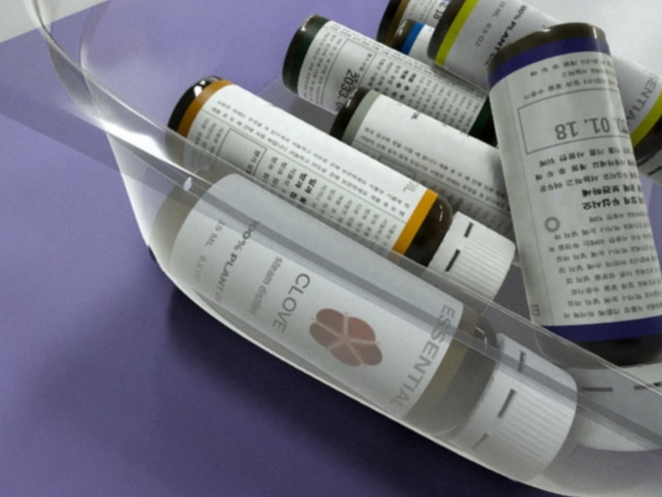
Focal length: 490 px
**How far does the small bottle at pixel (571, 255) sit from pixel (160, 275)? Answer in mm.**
82 mm.

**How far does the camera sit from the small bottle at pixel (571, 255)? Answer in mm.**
88 mm.

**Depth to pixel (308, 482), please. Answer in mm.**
87 mm.

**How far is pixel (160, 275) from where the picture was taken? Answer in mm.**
104 mm.

